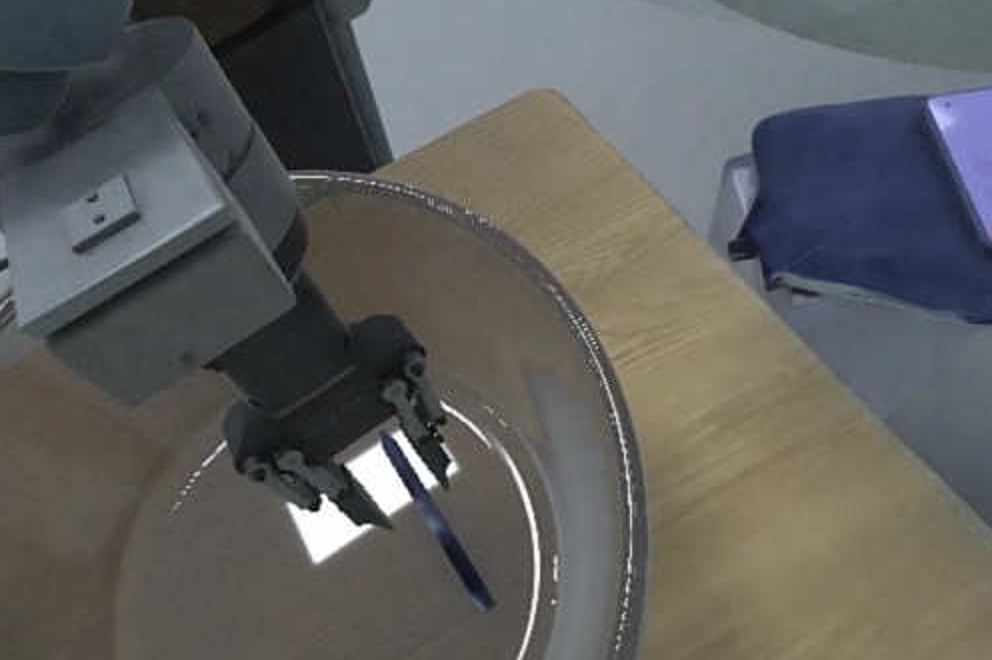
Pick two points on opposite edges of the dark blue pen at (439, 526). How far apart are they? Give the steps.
Physical size: about 13.6 cm
Edges: (382, 430), (489, 610)
Size in pixels = sqrt((489 - 382)^2 + (610 - 430)^2) = 209 px
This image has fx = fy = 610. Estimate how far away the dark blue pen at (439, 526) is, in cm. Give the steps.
Distance from the camera = focal length * physical size / size in pixels = 610 * 13.6 / 209 = 39.7 cm
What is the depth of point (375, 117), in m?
0.67
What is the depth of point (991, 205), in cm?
46.9
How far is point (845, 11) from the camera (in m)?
0.14
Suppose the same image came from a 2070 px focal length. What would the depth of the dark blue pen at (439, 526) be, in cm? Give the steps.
Distance from the camera = focal length * physical size / size in pixels = 2070 * 13.6 / 209 = 134.7 cm
